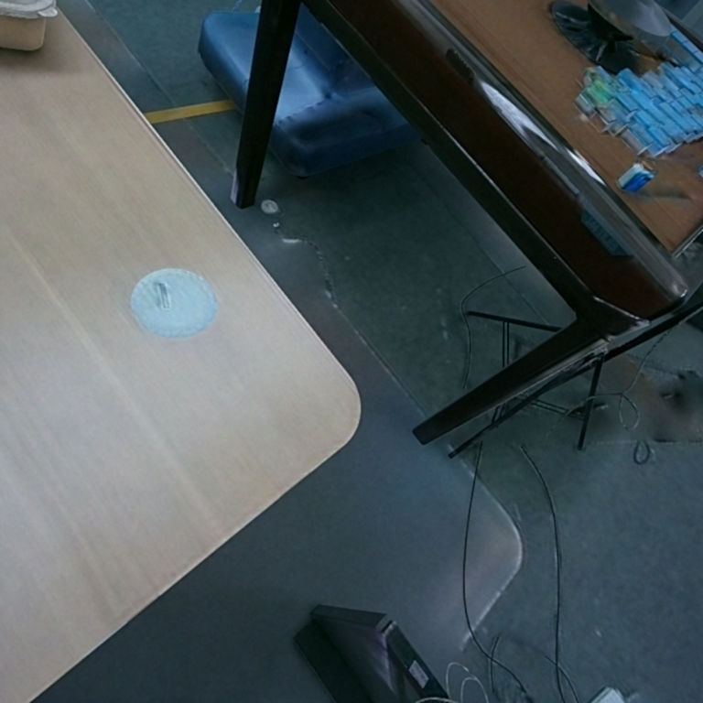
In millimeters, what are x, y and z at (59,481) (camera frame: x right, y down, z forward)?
(-209, 94, 328)

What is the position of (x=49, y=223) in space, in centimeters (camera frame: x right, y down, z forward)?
(-27.1, -11.5, 41.0)

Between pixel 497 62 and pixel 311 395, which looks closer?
pixel 311 395

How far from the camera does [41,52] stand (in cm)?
49.1

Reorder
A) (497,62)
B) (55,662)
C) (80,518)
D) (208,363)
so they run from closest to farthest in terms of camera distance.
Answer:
(55,662), (80,518), (208,363), (497,62)

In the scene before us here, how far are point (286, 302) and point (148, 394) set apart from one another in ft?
0.509

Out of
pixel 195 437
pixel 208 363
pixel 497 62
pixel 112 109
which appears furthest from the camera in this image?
pixel 497 62

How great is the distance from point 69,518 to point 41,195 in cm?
29.1

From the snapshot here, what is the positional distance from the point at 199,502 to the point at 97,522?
69 millimetres

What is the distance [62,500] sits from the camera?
1.064 feet

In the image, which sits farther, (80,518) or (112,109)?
(112,109)

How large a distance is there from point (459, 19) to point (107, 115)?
629 millimetres

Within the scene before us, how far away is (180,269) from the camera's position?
43.4 cm

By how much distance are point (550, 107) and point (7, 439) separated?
862 mm

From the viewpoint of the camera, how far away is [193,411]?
38.1cm

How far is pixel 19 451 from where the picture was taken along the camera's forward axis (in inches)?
12.92

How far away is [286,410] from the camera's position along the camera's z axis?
409mm

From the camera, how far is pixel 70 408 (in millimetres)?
351

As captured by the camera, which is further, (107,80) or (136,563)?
(107,80)

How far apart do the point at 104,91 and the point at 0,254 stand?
0.764 feet

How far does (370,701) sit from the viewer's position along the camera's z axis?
95.7 cm

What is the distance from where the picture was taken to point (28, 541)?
1.010 ft

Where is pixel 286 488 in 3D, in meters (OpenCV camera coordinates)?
(-0.054, 0.114, 0.380)
